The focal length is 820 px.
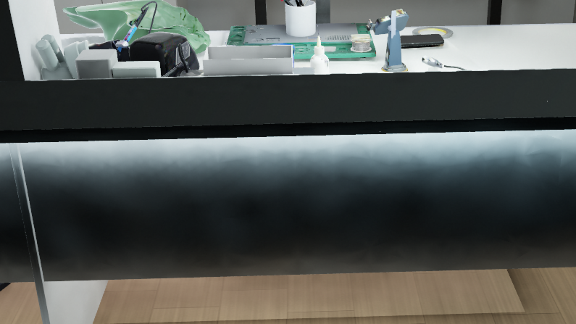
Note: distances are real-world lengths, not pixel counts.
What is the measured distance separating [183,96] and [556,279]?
4.608 feet

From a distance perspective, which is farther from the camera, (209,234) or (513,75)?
(209,234)

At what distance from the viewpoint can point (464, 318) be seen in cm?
235.6

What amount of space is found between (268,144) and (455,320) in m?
0.901

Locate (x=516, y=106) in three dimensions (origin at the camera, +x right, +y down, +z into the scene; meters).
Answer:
(0.492, -0.119, 1.749)

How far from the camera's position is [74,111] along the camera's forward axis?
176.1 centimetres

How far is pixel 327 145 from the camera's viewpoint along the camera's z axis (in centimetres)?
181.4

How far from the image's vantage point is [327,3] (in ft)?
8.643

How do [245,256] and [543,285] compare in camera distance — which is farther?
[543,285]

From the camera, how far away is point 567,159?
71.83 inches

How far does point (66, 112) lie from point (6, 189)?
0.833 feet

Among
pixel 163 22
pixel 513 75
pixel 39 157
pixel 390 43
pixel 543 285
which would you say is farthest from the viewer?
pixel 543 285

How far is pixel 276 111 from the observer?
5.766ft

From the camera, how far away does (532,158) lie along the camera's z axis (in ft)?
5.985

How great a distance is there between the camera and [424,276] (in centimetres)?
256.0

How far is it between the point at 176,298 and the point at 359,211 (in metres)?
0.847

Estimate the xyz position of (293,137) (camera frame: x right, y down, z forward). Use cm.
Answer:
(1.1, -5.4, 180.6)
